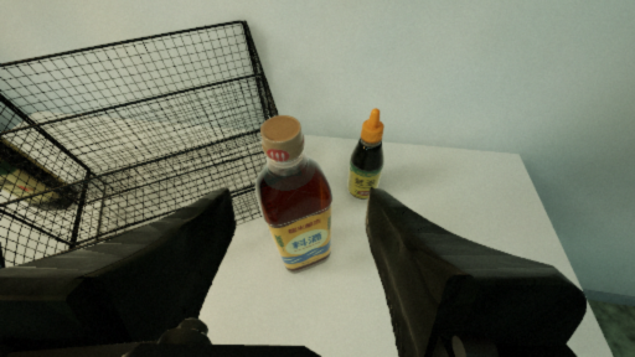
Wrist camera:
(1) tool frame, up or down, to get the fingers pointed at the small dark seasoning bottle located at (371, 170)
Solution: Down
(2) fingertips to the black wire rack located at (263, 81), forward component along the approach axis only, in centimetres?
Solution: About 30 centimetres
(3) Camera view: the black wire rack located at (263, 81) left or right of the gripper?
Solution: Left
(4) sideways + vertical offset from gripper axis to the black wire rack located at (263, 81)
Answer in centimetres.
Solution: 7 centimetres to the left; 4 centimetres up
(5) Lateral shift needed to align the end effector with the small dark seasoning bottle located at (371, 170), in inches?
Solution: 4 inches to the right
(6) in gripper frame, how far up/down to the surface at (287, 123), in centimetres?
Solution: 2 centimetres up
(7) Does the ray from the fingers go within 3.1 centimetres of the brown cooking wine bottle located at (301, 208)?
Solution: No
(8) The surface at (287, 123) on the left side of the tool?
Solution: Yes
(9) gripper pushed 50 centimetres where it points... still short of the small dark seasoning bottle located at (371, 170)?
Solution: No
